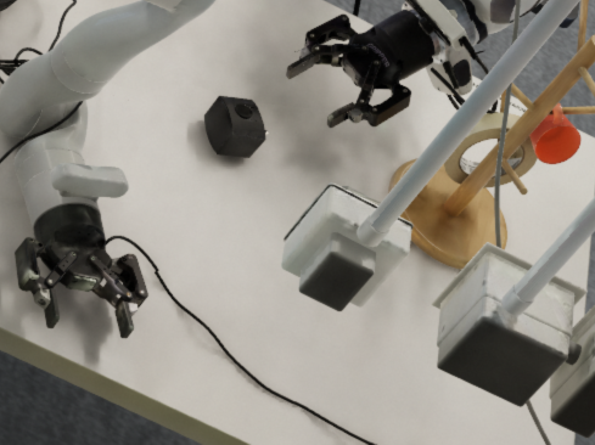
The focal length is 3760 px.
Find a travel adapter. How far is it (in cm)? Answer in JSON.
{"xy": [234, 123], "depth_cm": 442.3}
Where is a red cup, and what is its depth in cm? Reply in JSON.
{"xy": [562, 136], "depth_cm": 452.0}
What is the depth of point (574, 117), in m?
6.092
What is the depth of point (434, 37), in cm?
454.3
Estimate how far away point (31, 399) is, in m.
5.079
